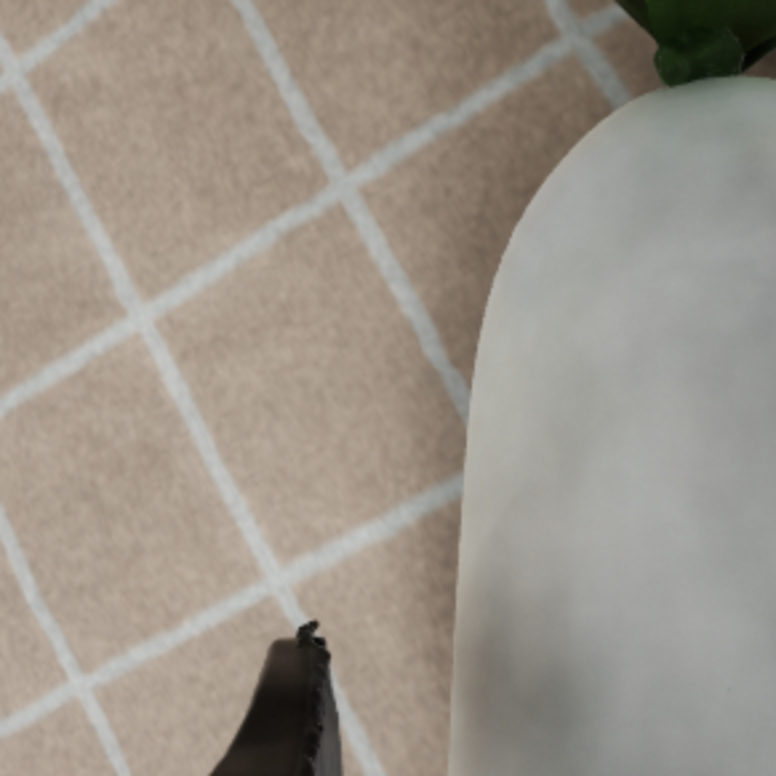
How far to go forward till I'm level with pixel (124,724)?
6 centimeters
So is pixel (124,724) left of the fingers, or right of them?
left
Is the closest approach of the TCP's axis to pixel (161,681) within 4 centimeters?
no
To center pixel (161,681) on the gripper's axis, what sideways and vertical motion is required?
left 6 centimeters, down 3 centimeters
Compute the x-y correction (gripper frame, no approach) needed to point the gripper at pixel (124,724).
left 7 centimeters, down 4 centimeters
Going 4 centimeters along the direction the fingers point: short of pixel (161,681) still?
yes
